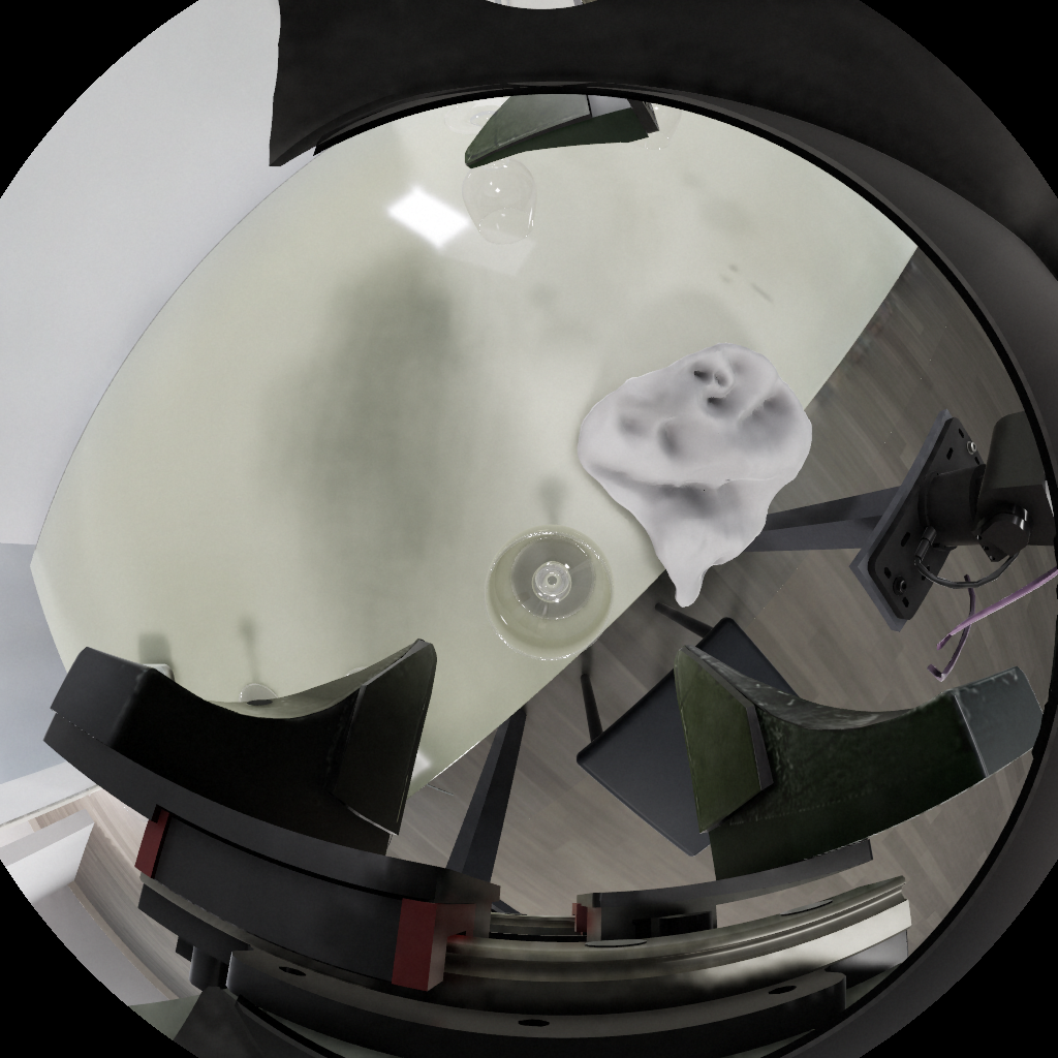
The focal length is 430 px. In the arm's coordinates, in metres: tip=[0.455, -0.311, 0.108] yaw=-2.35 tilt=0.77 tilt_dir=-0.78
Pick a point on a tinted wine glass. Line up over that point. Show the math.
Tinted wine glass: pixel (571, 590)
Going straight down, the gripper lands at: (555, 608)
Error right in the picture ≈ 0.009 m
Error up in the picture ≈ 0.011 m
Picture right, in the arm's axes = (cos(yaw), sin(yaw)) = (cos(-2.35), sin(-2.35)) = (-0.703, -0.711)
Picture up, in the arm's axes = (-sin(yaw), cos(yaw)) = (0.711, -0.703)
Move = error right × picture right + error up × picture up = 0.009 × (-0.703, -0.711) + 0.011 × (0.711, -0.703) = (0.001, -0.014) m
Target = tip + move = (0.455, -0.311) + (0.001, -0.014) = (0.456, -0.325) m
Distance to move = √(0.001² + (-0.014)²) = 0.014 m
Lined up already (within 0.02 m)? 0.014 < 0.02, so yes
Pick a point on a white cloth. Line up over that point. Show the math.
White cloth: pixel (707, 502)
Going straight down, the gripper lands at: (555, 608)
Error right in the picture ≈ 0.102 m
Error up in the picture ≈ 0.065 m
Picture right, in the arm's axes = (cos(yaw), sin(yaw)) = (cos(-2.35), sin(-2.35)) = (-0.703, -0.711)
Picture up, in the arm's axes = (-sin(yaw), cos(yaw)) = (0.711, -0.703)
Move = error right × picture right + error up × picture up = 0.102 × (-0.703, -0.711) + 0.065 × (0.711, -0.703) = (-0.025, -0.118) m
Target = tip + move = (0.455, -0.311) + (-0.025, -0.118) = (0.430, -0.429) m
Distance to move = √((-0.025)² + (-0.118)²) = 0.121 m
Lined up already (within 0.02 m)? 0.121 ≥ 0.02, so no
